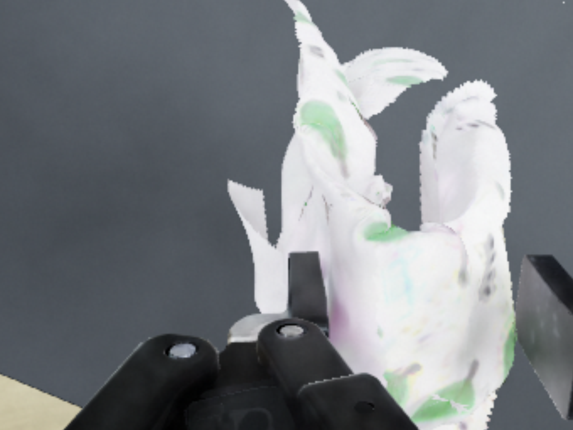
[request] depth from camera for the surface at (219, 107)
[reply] 0.53 m
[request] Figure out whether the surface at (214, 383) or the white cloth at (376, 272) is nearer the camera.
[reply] the surface at (214, 383)
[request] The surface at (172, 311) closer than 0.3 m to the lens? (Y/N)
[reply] N
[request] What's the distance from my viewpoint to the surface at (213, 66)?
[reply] 0.52 m
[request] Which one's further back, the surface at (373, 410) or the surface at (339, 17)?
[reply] the surface at (339, 17)
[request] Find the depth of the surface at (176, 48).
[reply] 0.51 m
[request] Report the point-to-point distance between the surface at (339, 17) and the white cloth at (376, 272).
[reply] 0.40 m
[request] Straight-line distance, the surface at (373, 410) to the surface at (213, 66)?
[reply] 0.45 m
